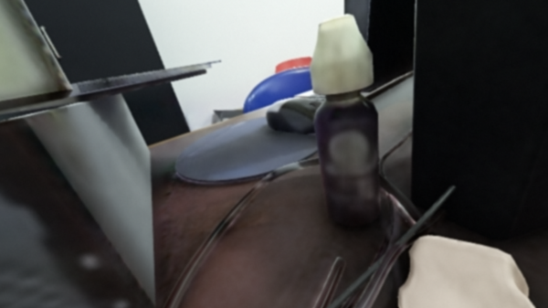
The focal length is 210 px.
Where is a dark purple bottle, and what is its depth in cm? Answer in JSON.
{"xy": [360, 203], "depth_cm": 12.1}
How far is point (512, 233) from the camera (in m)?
0.100
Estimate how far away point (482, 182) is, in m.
0.100
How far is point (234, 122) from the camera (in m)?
0.443
